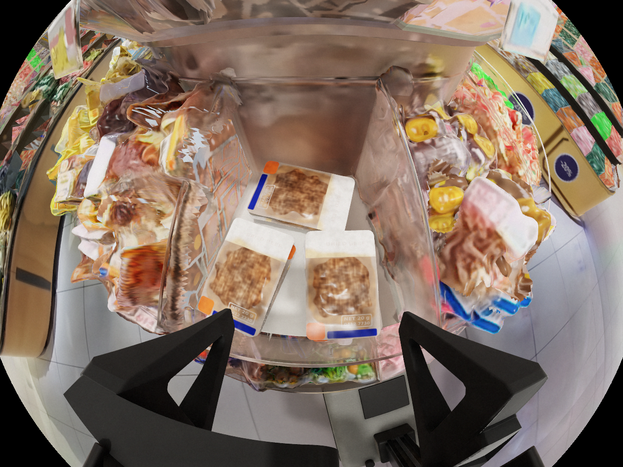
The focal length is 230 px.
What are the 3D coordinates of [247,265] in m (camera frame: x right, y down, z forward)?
(-0.071, 0.036, 0.249)

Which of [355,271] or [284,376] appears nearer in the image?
[355,271]

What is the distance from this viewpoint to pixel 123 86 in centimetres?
18.8

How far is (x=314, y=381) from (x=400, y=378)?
54.9cm

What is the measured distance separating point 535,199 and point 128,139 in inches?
16.73

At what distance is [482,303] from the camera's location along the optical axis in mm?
150

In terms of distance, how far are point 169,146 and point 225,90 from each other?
0.078m

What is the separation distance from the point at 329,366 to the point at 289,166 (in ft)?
0.788

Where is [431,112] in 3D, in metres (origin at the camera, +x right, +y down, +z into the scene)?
(0.138, -0.139, 0.215)

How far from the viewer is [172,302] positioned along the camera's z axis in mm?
175

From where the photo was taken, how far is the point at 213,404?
0.255 ft

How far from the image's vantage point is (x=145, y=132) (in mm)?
180

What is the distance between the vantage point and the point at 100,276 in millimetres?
150

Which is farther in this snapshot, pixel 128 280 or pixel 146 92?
pixel 146 92

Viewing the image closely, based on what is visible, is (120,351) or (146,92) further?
(146,92)

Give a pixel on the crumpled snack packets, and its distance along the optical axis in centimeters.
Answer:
[155, 152], 15.7 centimeters

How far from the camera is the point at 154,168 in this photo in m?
0.160

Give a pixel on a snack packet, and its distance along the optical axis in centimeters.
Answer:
[355,292], 23.9 centimeters

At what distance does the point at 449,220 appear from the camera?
195 millimetres
